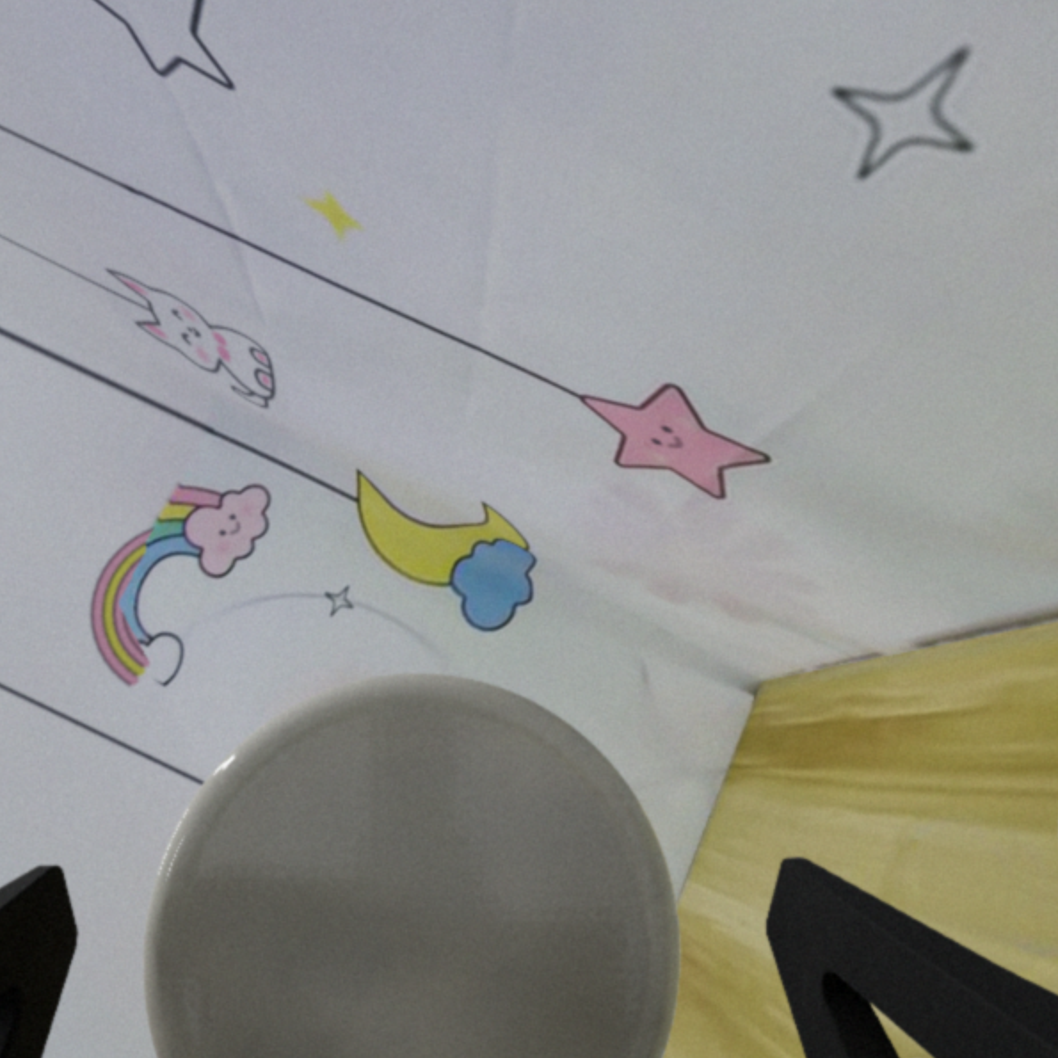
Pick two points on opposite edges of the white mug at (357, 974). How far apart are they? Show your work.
Physical size ≈ 8.1 cm
Edge pixels: (144, 953), (675, 1006)
Size in the image = √((675 − 144)² + (1006 − 953)²) = 534 px
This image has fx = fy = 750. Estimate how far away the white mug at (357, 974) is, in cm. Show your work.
Distance from the camera = focal length × physical size ÷ size in the image = 750 × 8.1 ÷ 534 = 11.4 cm
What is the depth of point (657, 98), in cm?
23.0
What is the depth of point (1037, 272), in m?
0.22
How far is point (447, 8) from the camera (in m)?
0.23
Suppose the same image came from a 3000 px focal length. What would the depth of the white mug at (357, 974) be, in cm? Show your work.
Distance from the camera = focal length × physical size ÷ size in the image = 3000 × 8.1 ÷ 534 = 45.5 cm
